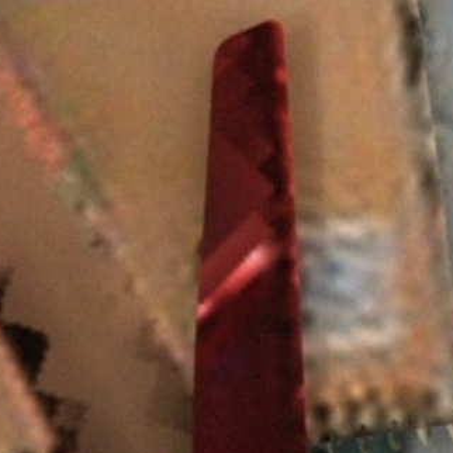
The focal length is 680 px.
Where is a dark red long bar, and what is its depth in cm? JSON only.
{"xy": [246, 307], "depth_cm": 18.1}
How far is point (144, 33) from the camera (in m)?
0.205
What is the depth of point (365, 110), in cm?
20.2
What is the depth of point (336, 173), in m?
0.200
